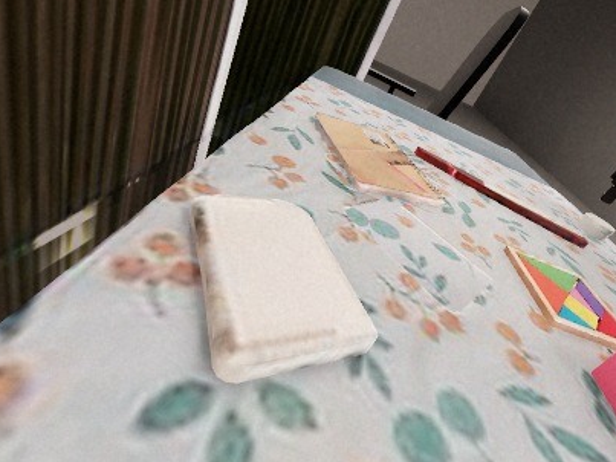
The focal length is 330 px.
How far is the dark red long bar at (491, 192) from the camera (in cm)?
55.6
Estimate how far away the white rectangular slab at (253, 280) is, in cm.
22.9
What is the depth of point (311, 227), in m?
0.275
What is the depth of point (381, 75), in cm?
159.1
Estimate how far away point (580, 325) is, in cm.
33.9
